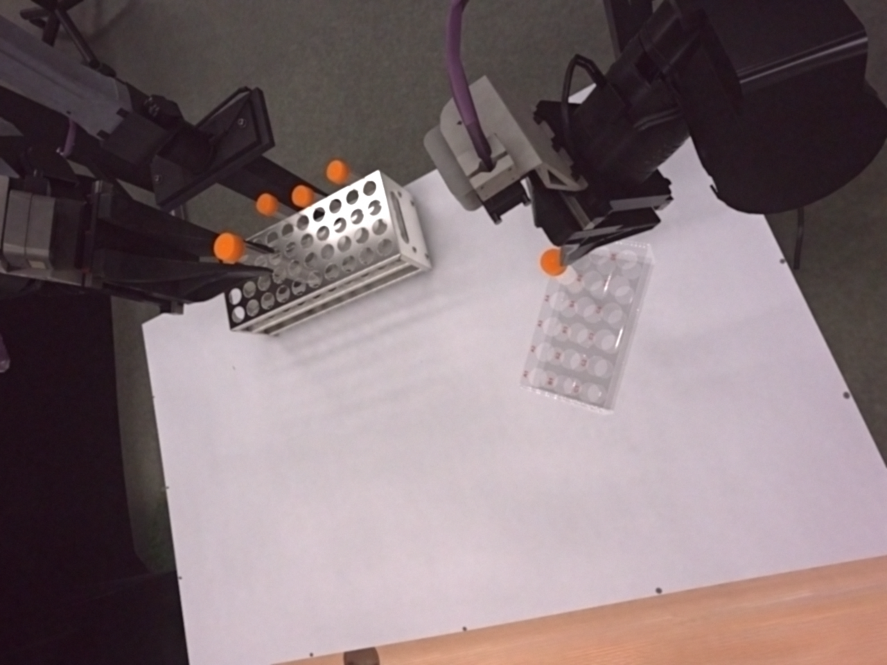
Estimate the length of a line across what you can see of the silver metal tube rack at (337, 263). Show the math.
Real size ≈ 26.2 cm
Opposite edges: (224, 297), (417, 215)
Size in pixels = sqrt((417 - 224)^2 + (297 - 215)^2) = 210 px
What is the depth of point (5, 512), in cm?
127.1
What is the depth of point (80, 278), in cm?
38.6
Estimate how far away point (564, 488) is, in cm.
52.9
